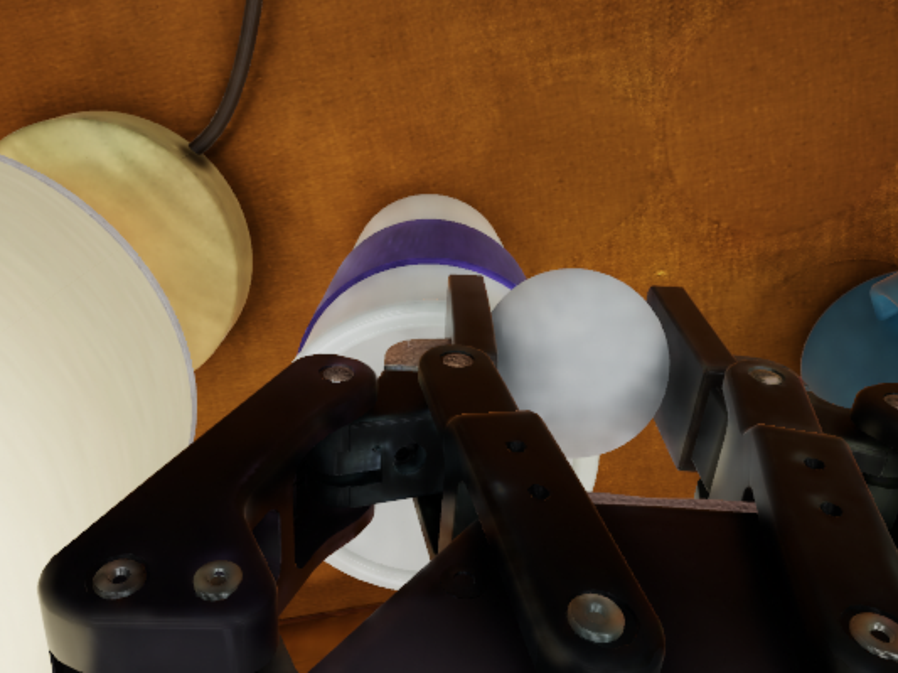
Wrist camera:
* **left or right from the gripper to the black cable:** Left
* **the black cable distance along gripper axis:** 172 mm
